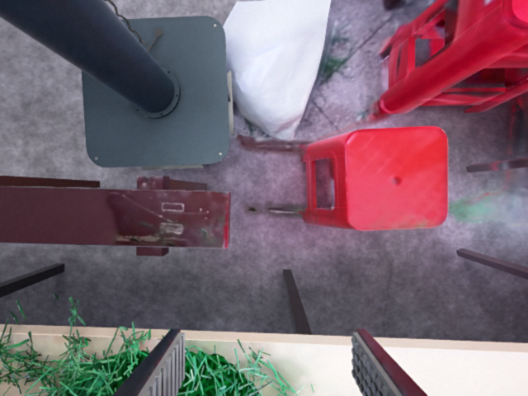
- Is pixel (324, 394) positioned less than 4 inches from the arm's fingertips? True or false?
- false
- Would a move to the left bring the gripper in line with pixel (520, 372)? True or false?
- false
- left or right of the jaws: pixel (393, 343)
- right
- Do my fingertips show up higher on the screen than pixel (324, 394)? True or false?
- true
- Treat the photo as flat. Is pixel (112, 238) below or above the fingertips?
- above
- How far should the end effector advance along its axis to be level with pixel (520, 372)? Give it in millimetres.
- roughly 170 millimetres
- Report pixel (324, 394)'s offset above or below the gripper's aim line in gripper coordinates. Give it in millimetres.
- down: 180 millimetres
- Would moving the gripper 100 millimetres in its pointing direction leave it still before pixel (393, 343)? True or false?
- true
